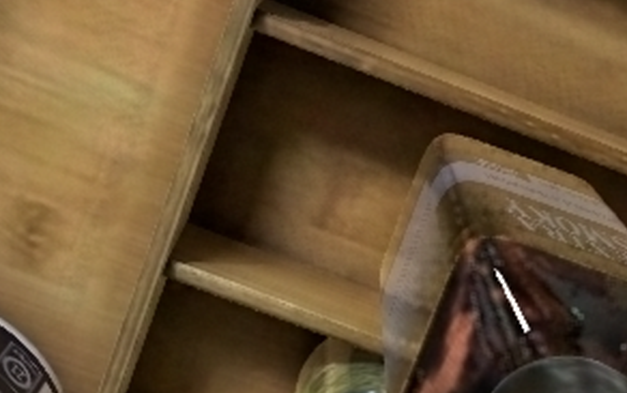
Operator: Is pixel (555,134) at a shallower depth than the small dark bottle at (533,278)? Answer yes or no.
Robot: No.
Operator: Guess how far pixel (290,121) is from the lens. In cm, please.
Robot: 34.2 cm.
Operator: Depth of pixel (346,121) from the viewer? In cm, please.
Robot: 34.2 cm.
